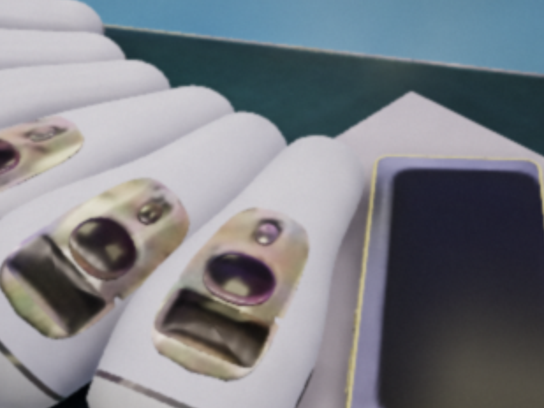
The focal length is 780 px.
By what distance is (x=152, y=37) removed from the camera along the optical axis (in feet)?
1.716

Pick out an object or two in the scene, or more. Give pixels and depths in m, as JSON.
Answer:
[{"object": "black phone", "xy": [492, 354], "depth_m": 0.292}]

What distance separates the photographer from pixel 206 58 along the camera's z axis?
497 mm

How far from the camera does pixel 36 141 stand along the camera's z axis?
352 millimetres

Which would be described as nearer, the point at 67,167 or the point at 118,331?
the point at 118,331

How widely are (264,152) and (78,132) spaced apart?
84mm

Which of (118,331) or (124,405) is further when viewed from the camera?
(118,331)

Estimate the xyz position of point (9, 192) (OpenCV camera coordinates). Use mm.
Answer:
(-108, -4, 332)

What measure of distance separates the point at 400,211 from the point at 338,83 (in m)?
0.130

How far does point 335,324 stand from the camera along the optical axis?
0.324m

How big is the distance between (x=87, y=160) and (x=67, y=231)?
65 mm

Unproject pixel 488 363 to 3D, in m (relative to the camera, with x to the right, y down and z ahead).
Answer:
(0.082, 0.060, 0.289)

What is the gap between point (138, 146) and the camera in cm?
37.0

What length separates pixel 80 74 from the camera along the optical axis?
0.415 meters

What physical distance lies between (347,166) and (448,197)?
50 millimetres

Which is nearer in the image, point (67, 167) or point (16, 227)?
point (16, 227)

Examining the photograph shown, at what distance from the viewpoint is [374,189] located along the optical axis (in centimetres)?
37.1

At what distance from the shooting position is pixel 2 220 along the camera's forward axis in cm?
29.9
